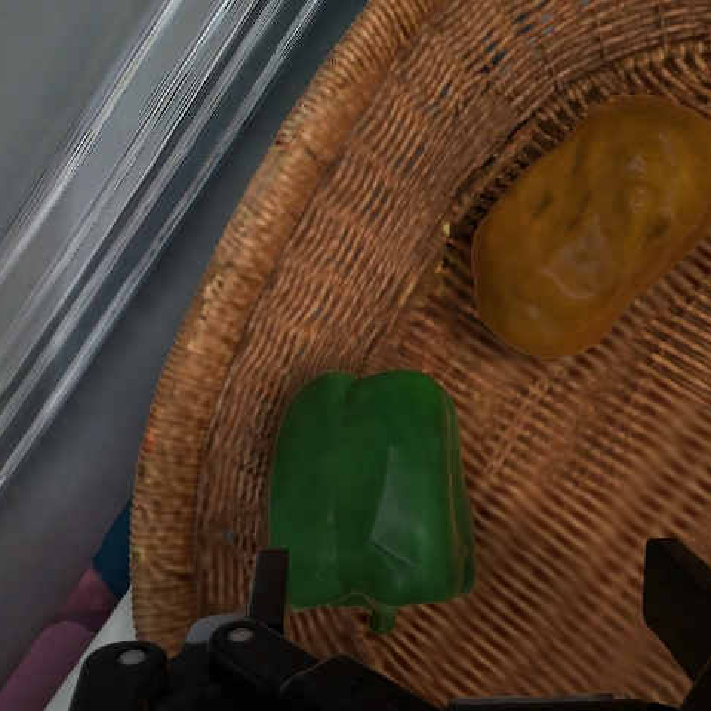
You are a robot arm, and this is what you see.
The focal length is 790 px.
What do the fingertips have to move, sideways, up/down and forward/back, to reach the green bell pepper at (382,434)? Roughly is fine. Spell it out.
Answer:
Two centimetres left / two centimetres up / four centimetres forward
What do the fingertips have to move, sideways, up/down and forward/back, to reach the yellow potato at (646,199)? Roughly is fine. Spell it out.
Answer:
Six centimetres right / nine centimetres up / four centimetres forward
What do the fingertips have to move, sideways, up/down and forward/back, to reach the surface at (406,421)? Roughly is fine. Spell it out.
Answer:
One centimetre left / two centimetres up / five centimetres forward
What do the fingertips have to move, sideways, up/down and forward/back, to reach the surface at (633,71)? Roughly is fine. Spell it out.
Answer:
Eight centimetres right / fourteen centimetres up / eleven centimetres forward
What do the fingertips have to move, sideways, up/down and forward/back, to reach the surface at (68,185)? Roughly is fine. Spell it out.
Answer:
Eighteen centimetres left / ten centimetres up / twenty-seven centimetres forward
